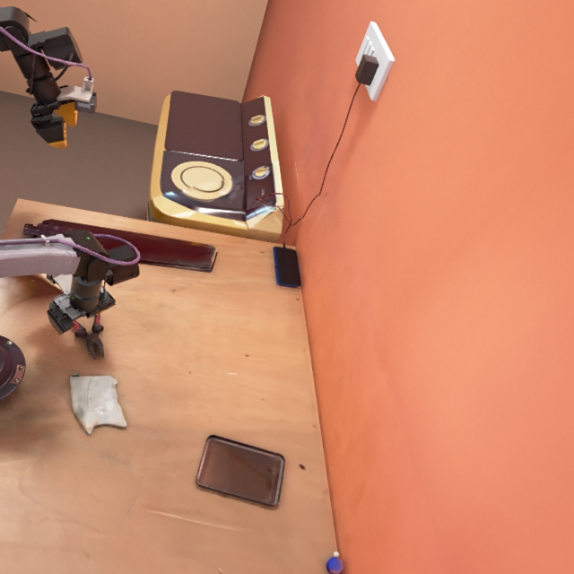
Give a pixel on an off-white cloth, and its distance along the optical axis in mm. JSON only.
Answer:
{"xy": [99, 389], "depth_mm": 1183}

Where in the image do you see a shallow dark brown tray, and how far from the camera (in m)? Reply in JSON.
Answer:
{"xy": [220, 468], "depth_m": 1.145}

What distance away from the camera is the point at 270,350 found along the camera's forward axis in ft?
4.62

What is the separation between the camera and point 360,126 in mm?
1346

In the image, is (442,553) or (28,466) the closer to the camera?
(442,553)

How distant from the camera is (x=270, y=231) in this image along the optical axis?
171.2 cm

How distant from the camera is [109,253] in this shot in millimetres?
1090

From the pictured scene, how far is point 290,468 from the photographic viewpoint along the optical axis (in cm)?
119.4

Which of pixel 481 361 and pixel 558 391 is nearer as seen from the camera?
pixel 558 391

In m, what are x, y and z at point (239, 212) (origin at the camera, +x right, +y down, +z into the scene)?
(-0.145, -0.230, 1.697)

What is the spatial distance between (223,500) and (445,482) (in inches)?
19.20

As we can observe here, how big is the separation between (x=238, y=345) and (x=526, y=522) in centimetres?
86.1

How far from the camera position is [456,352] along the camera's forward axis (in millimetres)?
821

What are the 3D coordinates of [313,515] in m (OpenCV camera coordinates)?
(0.054, 0.469, 1.136)

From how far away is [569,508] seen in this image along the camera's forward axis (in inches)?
22.92

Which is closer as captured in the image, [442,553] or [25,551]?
[442,553]

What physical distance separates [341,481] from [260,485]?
6.61 inches

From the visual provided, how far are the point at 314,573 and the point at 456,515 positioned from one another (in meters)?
0.41

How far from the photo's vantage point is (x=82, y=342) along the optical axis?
4.136ft

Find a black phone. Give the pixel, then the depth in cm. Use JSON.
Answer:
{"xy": [291, 272], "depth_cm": 162.9}
